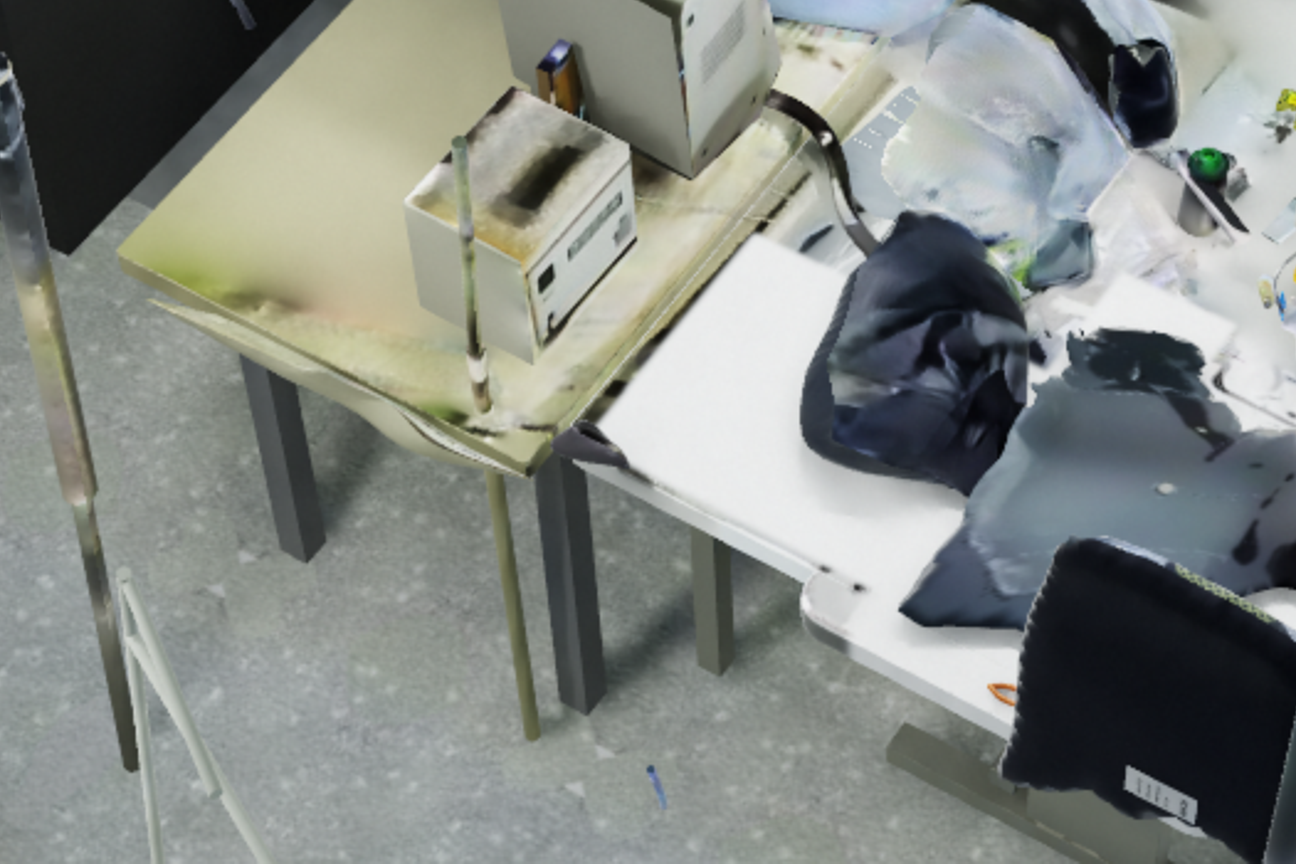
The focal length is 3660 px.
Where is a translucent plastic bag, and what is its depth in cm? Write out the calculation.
Location: (988, 82)
Edge pixels: (963, 219), (1059, 43)
Size in pixels = sqrt((1059 - 963)**2 + (219 - 43)**2) = 200 px
Physical size ~ 27.4 cm
Depth = focal length * physical size / size in pixels = 3660 * 27.4 / 200 = 501.4 cm
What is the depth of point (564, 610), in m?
5.024
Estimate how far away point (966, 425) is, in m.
4.420
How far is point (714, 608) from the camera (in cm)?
511.0
